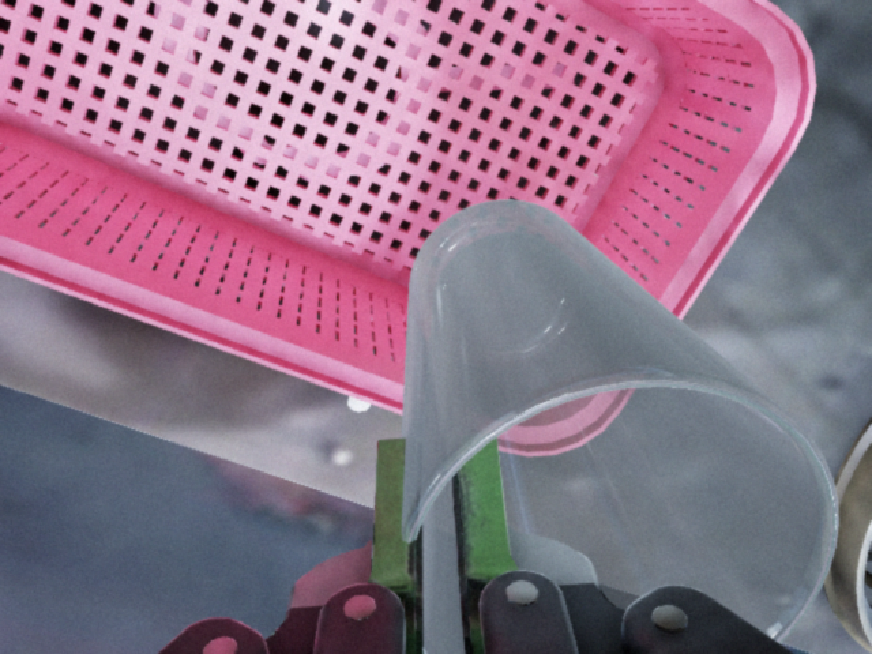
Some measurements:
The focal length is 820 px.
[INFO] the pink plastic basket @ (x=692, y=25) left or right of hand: right
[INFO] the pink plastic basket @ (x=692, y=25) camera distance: 218mm
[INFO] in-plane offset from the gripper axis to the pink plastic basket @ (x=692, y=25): right 70mm and up 73mm
